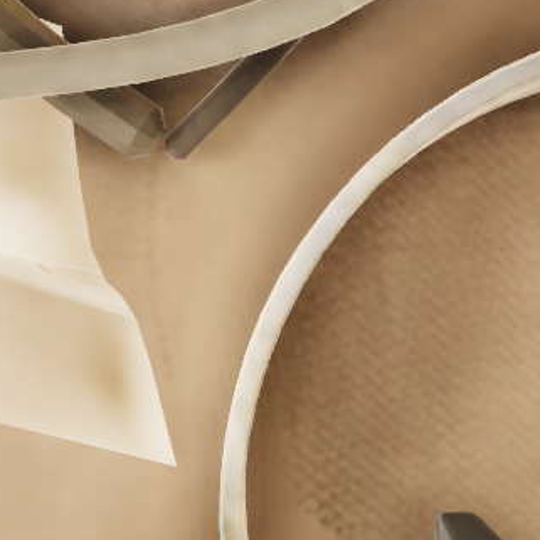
Q1. Taking 0.2 meters as the threshold, is the spot at pixel (x=497, y=296) beyond it from the camera? Yes or no?
A1. No

Q2. Along the viewing direction, how far away is the spot at pixel (x=182, y=157)? Round it. Reply in plain English.
A2. It's about 0.10 meters away.

Q3. What's the distance to the spot at pixel (x=169, y=520) from the camera position? Round it. Reply in plain English.
A3. It's 0.10 meters away.

Q4. What's the distance from my viewpoint to the spot at pixel (x=384, y=404)? Round it. Reply in plain English.
A4. About 0.10 meters from the camera.

Q5. So how far away from us is the spot at pixel (x=214, y=268) in this picture? Round it. Reply in plain English.
A5. Roughly 0.10 meters from the viewpoint.

Q6. What distance separates the spot at pixel (x=330, y=453) from the camera? Round it. Reply in plain English.
A6. That's 0.10 meters.

Q7. I'd like the distance from the camera to the spot at pixel (x=111, y=100). Round it. Reply in plain English.
A7. That's 0.10 meters.

